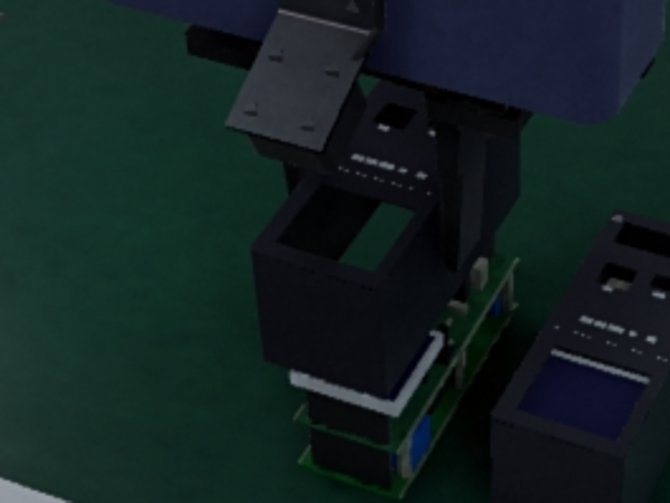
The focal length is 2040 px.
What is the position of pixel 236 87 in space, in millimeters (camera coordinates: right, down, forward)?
(-36, -61, 757)

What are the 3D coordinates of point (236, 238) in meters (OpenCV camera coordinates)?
(-0.033, -0.004, 0.693)

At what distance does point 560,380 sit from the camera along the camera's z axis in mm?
578

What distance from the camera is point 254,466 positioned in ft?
2.02

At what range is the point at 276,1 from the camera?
1.706 feet

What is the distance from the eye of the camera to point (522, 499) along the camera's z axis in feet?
1.91

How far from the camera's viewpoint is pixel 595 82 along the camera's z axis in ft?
1.61

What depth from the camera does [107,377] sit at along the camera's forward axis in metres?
0.65

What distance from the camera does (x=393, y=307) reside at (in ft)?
1.82

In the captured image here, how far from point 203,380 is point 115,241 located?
2.98 inches

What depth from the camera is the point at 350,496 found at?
0.60 metres

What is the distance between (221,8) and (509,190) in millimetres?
129

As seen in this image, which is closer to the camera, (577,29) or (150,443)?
(577,29)

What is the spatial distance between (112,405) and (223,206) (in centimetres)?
9.9

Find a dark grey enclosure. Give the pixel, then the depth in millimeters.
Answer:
(547, 478), 572 millimeters

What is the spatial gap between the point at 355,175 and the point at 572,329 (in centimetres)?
7.8
